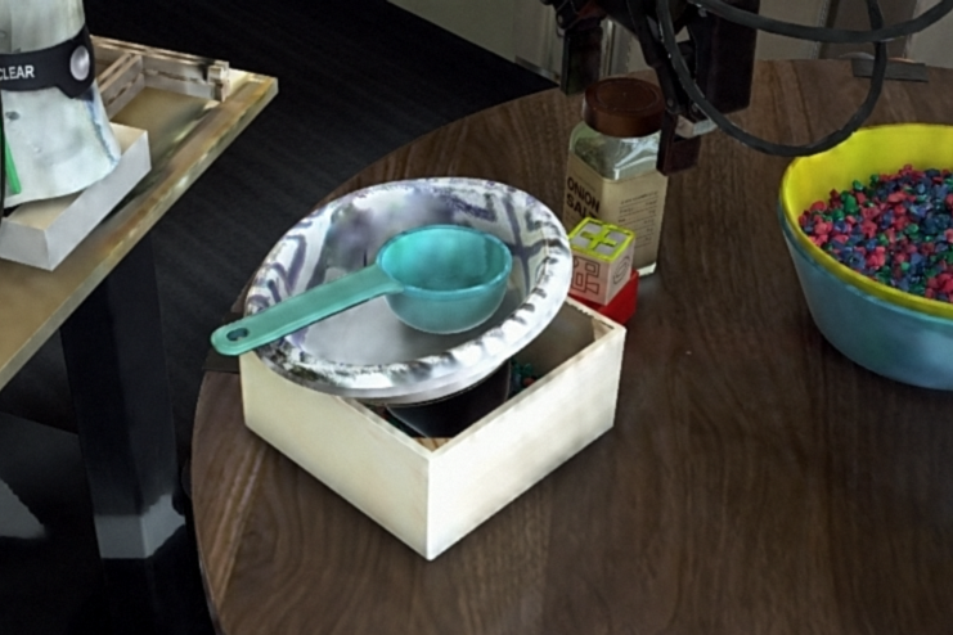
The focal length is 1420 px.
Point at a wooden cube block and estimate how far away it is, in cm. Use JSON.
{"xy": [598, 271], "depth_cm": 72.9}
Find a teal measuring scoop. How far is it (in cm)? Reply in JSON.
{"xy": [444, 283], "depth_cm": 69.1}
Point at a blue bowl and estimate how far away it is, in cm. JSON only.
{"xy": [898, 355], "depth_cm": 70.5}
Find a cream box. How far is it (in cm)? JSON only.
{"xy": [477, 485], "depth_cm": 63.8}
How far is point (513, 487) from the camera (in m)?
0.66
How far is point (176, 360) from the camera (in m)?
2.39
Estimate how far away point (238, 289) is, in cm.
254.6
